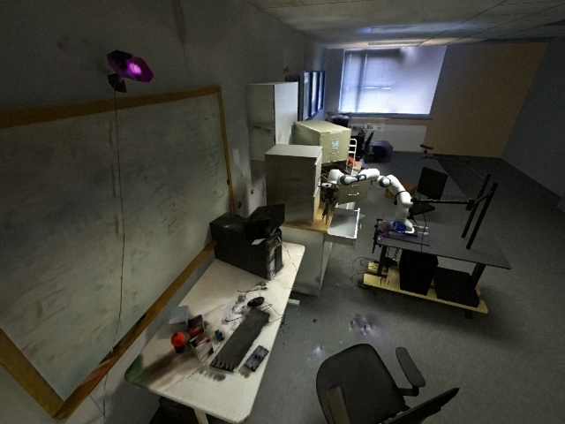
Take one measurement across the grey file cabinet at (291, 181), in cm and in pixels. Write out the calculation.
True span ≈ 76.2 cm
Edge pixels: (289, 222), (294, 145)
Span in pixels = sqrt((294 - 289)^2 + (222 - 145)^2) = 77 px
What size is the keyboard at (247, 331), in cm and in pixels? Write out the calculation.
True span ≈ 44.5 cm
Edge pixels: (221, 369), (263, 311)
Span in pixels = sqrt((263 - 221)^2 + (369 - 311)^2) = 72 px
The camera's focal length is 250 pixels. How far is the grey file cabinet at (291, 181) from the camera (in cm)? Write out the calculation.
Depth = focal length * true span / span in pixels = 250 * 76.2 / 77 = 247.4 cm
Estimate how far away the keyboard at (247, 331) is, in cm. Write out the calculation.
Depth = focal length * true span / span in pixels = 250 * 44.5 / 72 = 154.5 cm
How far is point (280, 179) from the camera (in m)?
2.345
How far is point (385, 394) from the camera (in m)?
1.568
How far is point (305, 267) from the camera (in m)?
2.706
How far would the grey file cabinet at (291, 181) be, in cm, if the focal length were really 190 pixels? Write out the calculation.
Depth = focal length * true span / span in pixels = 190 * 76.2 / 77 = 188.0 cm
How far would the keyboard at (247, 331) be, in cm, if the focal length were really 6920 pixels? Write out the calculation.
Depth = focal length * true span / span in pixels = 6920 * 44.5 / 72 = 4276.9 cm
